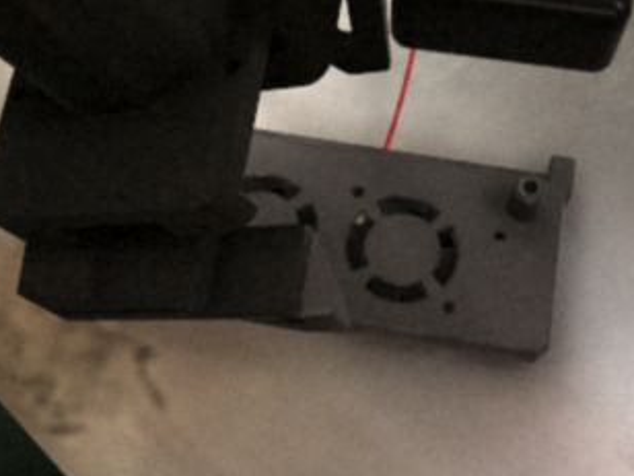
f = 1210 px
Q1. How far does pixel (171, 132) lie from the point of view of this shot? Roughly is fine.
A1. It's 10 in away.

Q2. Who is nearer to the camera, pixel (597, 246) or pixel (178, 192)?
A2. Pixel (178, 192) is nearer the lens.

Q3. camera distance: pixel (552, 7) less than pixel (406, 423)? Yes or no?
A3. yes

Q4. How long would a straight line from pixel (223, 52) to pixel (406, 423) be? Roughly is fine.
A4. Estimated: 6 in.

